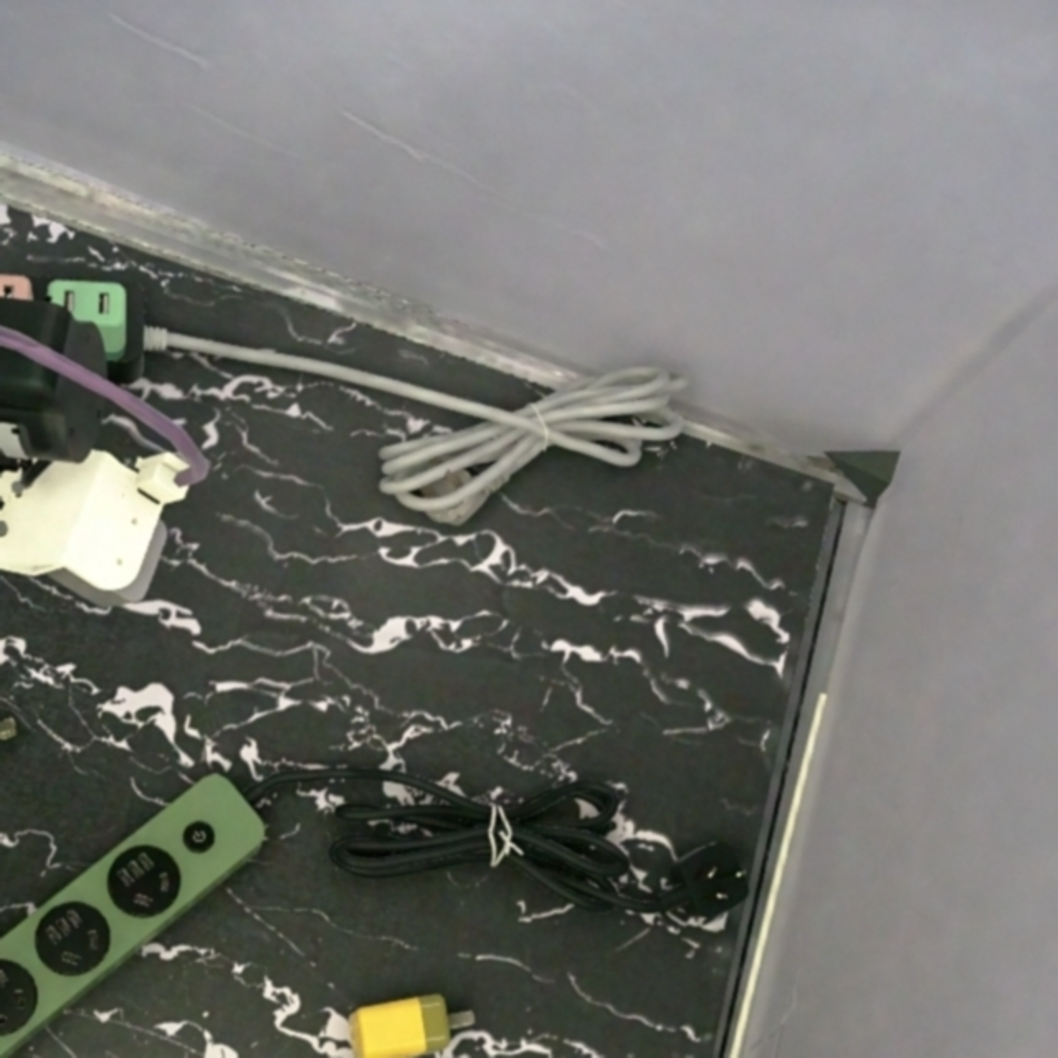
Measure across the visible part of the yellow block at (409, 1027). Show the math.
Actual span ≈ 6.4 cm
Opposite edges: (350, 1037), (474, 1017)
Apparent span = sqrt((474 - 350)^2 + (1037 - 1017)^2) = 126 px
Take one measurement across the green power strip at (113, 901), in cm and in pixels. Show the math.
Actual span ≈ 4.7 cm
Opposite edges: (87, 869), (147, 942)
Apparent span = sqrt((147 - 87)^2 + (942 - 869)^2) = 94 px
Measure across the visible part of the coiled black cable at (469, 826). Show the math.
Actual span ≈ 15.7 cm
Opposite edges: (334, 806), (624, 851)
Apparent span = sqrt((624 - 334)^2 + (851 - 806)^2) = 293 px
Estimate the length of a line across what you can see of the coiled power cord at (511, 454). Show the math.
Actual span ≈ 17.1 cm
Opposite edges: (395, 495), (667, 401)
Apparent span = sqrt((667 - 395)^2 + (495 - 401)^2) = 288 px
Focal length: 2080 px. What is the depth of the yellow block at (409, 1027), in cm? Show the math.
Depth = focal length * actual span / apparent span = 2080 * 6.4 / 126 = 105.7 cm
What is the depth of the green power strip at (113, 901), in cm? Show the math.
Depth = focal length * actual span / apparent span = 2080 * 4.7 / 94 = 104.0 cm
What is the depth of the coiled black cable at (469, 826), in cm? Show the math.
Depth = focal length * actual span / apparent span = 2080 * 15.7 / 293 = 111.5 cm
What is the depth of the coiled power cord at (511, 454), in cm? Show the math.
Depth = focal length * actual span / apparent span = 2080 * 17.1 / 288 = 123.5 cm
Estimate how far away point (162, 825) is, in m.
1.06
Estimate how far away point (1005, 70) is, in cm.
90.1
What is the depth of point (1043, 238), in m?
1.00
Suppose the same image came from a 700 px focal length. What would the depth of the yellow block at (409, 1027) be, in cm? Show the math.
Depth = focal length * actual span / apparent span = 700 * 6.4 / 126 = 35.6 cm
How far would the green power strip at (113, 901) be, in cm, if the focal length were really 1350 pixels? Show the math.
Depth = focal length * actual span / apparent span = 1350 * 4.7 / 94 = 67.5 cm
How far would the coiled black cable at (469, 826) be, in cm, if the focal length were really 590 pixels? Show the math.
Depth = focal length * actual span / apparent span = 590 * 15.7 / 293 = 31.6 cm
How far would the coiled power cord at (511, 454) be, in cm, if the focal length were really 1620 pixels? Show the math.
Depth = focal length * actual span / apparent span = 1620 * 17.1 / 288 = 96.2 cm
